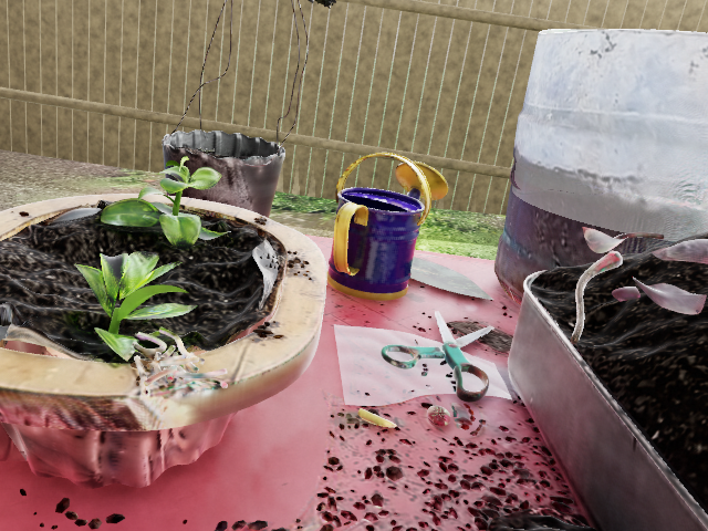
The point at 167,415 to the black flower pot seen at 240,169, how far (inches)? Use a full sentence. The distance separating the point at 167,415 and the black flower pot seen at 240,169 is roughly 16.4 in.
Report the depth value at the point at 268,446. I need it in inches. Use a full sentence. The point at 268,446 sits 16.2 in from the camera.
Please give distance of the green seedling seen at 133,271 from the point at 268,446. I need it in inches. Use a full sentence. From the green seedling seen at 133,271 to the point at 268,446 it is 5.8 in.
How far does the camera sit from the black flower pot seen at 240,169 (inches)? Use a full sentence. In camera coordinates, the black flower pot seen at 240,169 has a depth of 26.0 in.
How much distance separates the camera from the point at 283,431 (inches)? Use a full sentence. From the viewpoint of this photo, the point at 283,431 is 16.9 in away.
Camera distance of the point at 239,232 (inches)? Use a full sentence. The z-distance from the camera to the point at 239,232 is 19.3 in.
